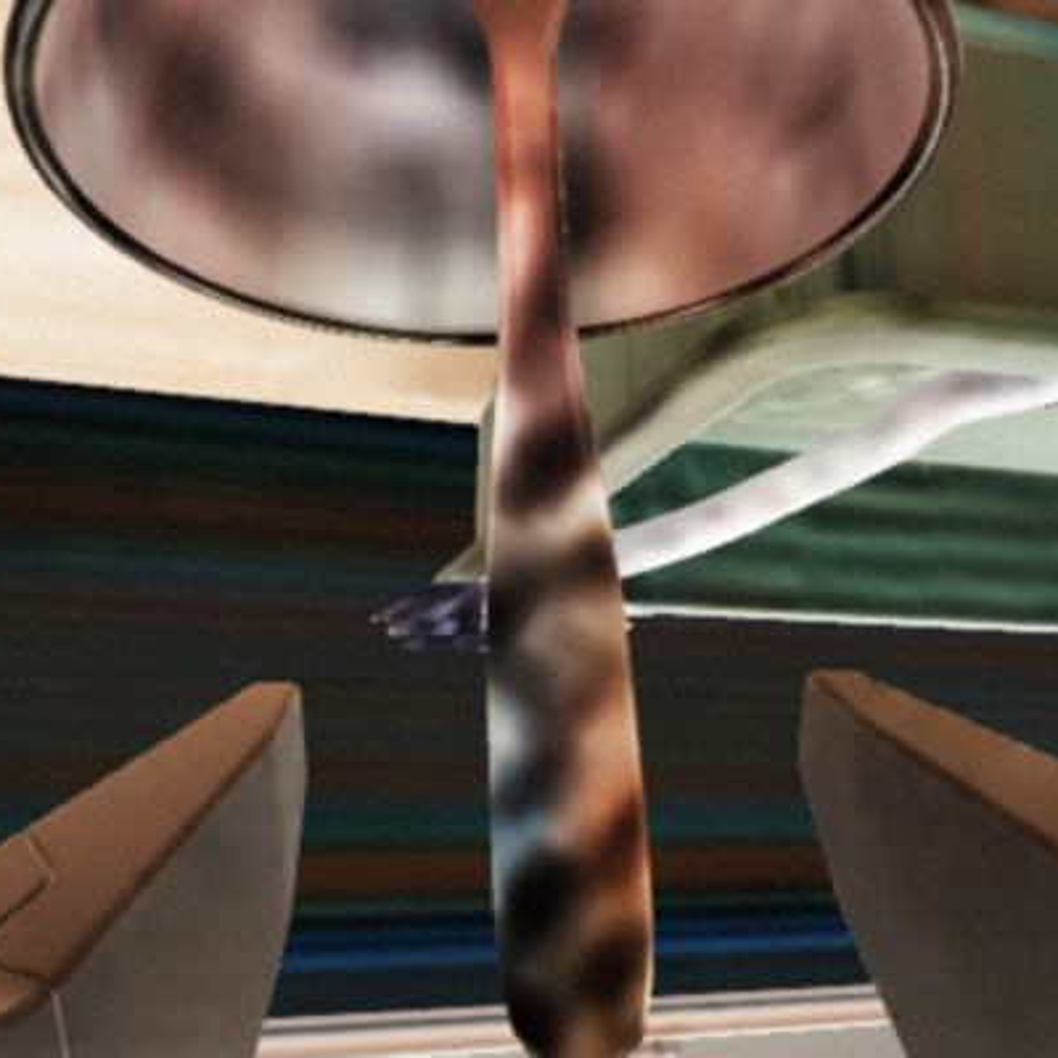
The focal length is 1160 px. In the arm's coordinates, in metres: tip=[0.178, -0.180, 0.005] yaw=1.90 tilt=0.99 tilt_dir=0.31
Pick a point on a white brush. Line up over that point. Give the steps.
White brush: pixel (752, 503)
Spot straight below the gripper: (543, 78)
Gap right in the image ≈ 0.072 m
Gap up in the image ≈ -0.206 m
Image right, in the arm's axes = (cos(yaw), sin(yaw)) = (cos(1.90), sin(1.90)) = (-0.323, 0.946)
Image up, in the arm's axes = (-sin(yaw), cos(yaw)) = (-0.946, -0.323)
Move = gap right × image right + gap up × image up = 0.072 × (-0.323, 0.946) + (-0.206) × (-0.946, -0.323) = (0.172, 0.135) m
Goal = tip + move = (0.178, -0.180) + (0.172, 0.135) = (0.350, -0.045) m
Length of the move = √(0.172² + 0.135²) = 0.219 m
Already lined up (within 0.02 m)? 0.219 ≥ 0.02, so no
